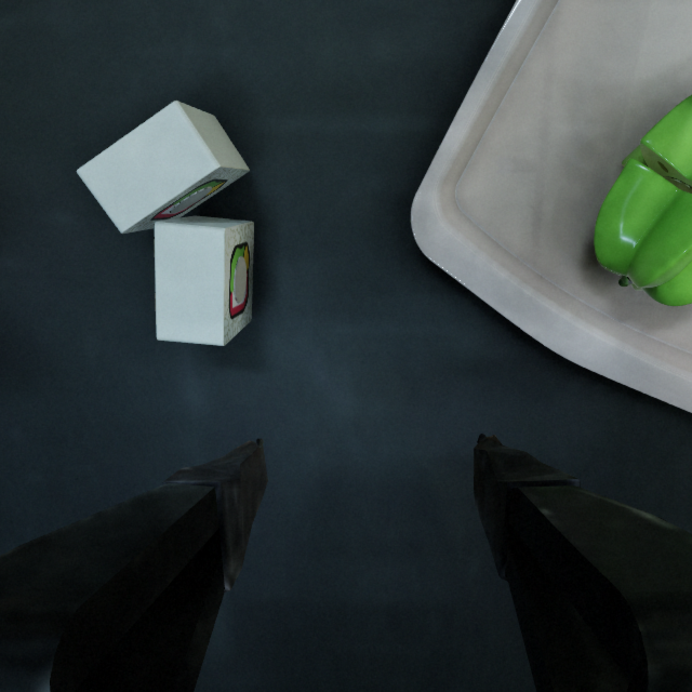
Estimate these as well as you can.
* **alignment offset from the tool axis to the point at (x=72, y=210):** 11.0 centimeters left and 3.9 centimeters up
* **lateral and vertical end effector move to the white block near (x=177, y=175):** 5.7 centimeters left and 5.7 centimeters up
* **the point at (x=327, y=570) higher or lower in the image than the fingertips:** lower
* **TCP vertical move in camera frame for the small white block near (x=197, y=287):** up
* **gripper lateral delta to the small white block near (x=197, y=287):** 5.4 centimeters left
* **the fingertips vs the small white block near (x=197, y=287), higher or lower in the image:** lower
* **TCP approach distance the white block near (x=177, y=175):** 5.4 centimeters
